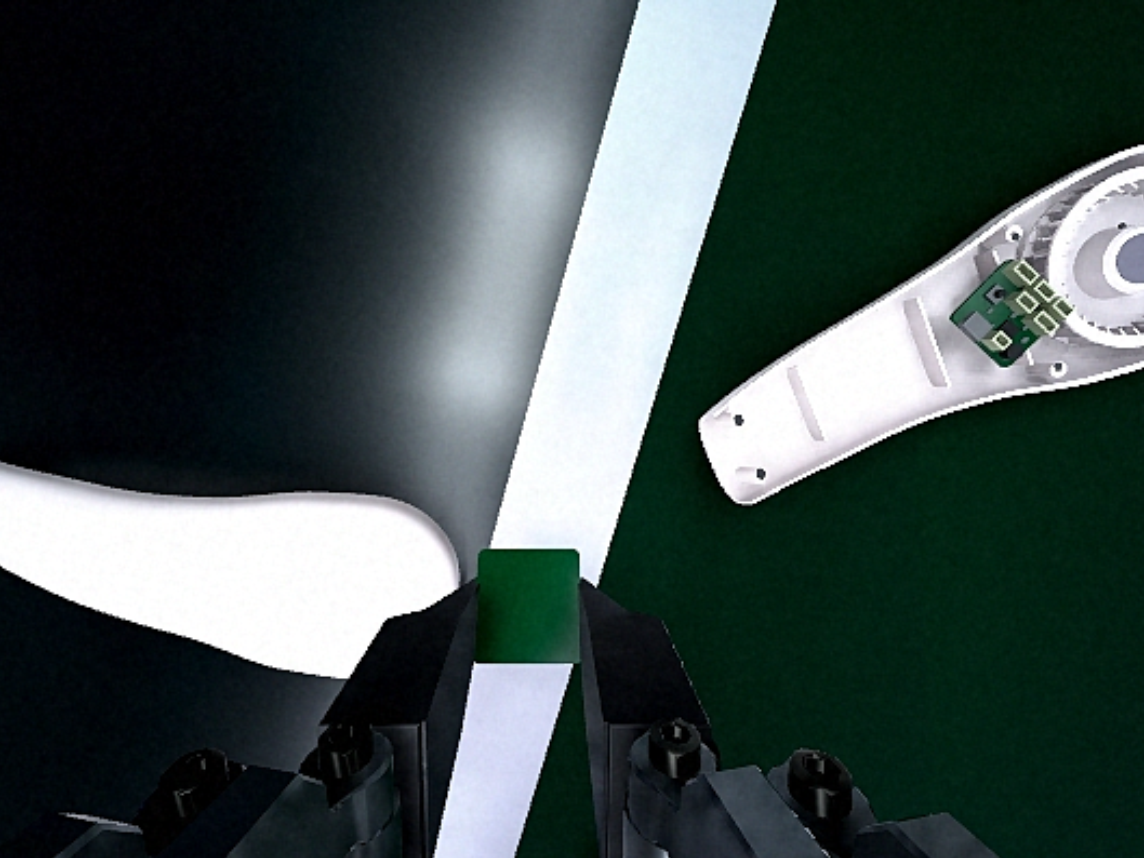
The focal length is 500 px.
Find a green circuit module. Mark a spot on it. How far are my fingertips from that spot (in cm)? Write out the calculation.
Where the fingertips would meet: pixel (529, 589), depth ≈ 11.9 cm
Green circuit module: pixel (517, 627), depth ≈ 10.5 cm
Forward = object depth − fingertip depth = 10.5 − 11.9 = -1.4 cm
Right of the fingertips ≈ -0.2 cm
Down from the fingertips ≈ 0.4 cm
Distance = √(forward² + right² + down²) = √((-1.4)² + (-0.2)² + 0.4²) = 1.5 cm
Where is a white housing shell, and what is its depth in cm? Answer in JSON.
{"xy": [117, 556], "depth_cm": 15.0}
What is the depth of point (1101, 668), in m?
0.183
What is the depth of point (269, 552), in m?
0.153
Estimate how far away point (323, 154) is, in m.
0.163
